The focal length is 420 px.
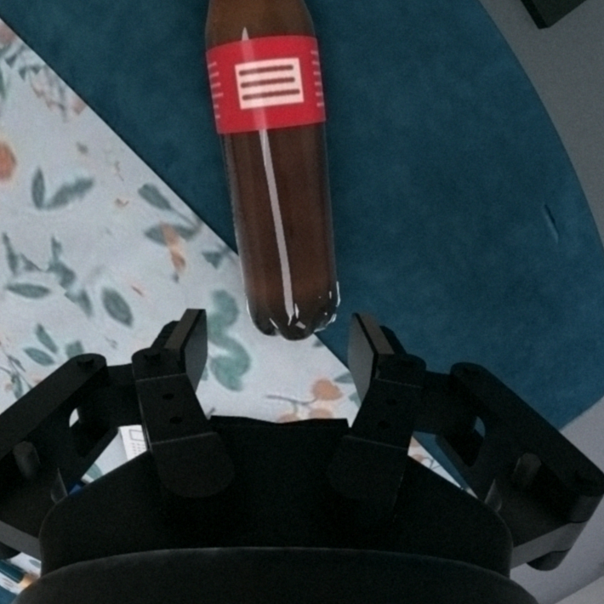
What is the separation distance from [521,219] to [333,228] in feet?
0.463

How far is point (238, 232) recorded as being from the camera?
0.751 feet

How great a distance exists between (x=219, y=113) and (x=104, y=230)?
12.5cm

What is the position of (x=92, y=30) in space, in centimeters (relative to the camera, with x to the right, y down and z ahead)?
(-13.0, -17.3, 20.4)

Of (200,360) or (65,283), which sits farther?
(65,283)

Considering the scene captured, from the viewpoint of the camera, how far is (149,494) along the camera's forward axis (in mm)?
65

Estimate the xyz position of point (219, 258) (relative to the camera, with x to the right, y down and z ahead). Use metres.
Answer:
(-0.056, -0.030, 0.279)

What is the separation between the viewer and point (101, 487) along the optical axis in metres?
0.064

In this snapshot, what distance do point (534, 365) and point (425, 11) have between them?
0.299 meters

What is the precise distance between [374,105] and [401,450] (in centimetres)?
22.6

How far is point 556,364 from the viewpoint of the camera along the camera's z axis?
1.117 ft

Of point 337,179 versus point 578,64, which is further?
point 578,64

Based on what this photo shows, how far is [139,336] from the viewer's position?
11.95 inches

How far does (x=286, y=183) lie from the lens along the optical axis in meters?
0.204

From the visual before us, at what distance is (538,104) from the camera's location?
23.8 cm

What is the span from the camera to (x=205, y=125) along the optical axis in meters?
0.240

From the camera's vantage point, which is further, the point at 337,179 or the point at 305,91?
the point at 337,179
